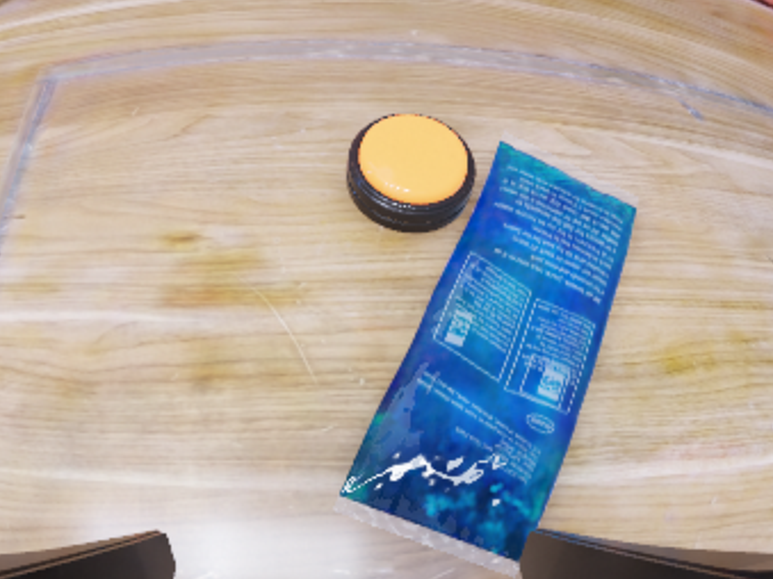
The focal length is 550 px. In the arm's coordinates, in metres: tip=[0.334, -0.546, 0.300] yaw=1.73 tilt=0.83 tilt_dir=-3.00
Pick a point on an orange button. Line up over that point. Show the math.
Orange button: pixel (413, 194)
Spot straight below the gripper: (334, 531)
Gap right in the image: about 0.049 m
Gap up in the image: about 0.203 m
Image right, in the arm's axes = (cos(yaw), sin(yaw)) = (cos(1.73), sin(1.73)) = (-0.159, 0.987)
Image up, in the arm's axes = (-sin(yaw), cos(yaw)) = (-0.987, -0.159)
Move = gap right * image right + gap up * image up = 0.049 * (-0.159, 0.987) + 0.203 * (-0.987, -0.159) = (-0.208, 0.016) m
New position = tip + move = (0.334, -0.546) + (-0.208, 0.016) = (0.126, -0.530) m
Length of the move = sqrt((-0.208)^2 + 0.016^2) = 0.209 m
Lined up before moving (within 0.02 m)? 0.209 >= 0.02, so no
